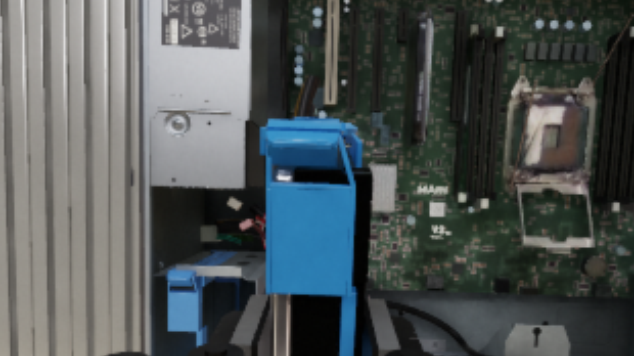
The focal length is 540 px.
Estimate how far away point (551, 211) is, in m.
0.487
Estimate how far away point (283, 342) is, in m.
0.136
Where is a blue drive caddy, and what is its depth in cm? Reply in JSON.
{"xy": [303, 252], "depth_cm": 12.7}
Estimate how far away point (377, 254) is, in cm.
49.5
